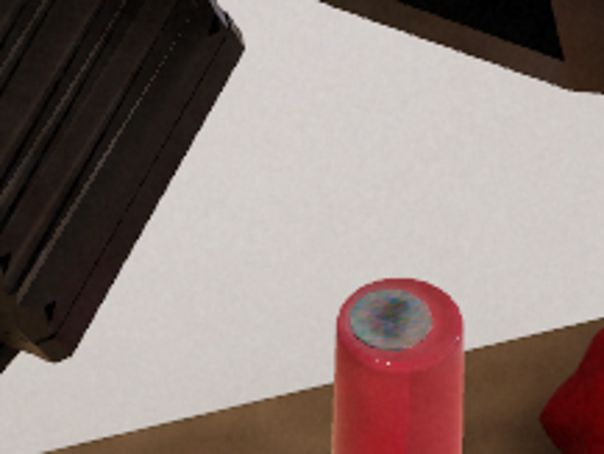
Operator: How far does point (226,26) lie from the point of view of this shot? A rough figure will do.
Robot: It's 41 cm away.
Operator: Check if point (9,199) is closer to camera than point (538,405). Write 1 for yes and 0 for no.
Robot: 1
Operator: Straight-line distance, point (226,26) to point (524,23)? A rough figure will do.
Robot: Roughly 3 cm in a straight line.
Operator: Find the distance between point (402,23) and the camera. A rough figure will do.
Robot: About 41 cm from the camera.
Operator: Depth of point (566,444) from the viewer? A rough figure will do.
Robot: Maybe 50 cm.
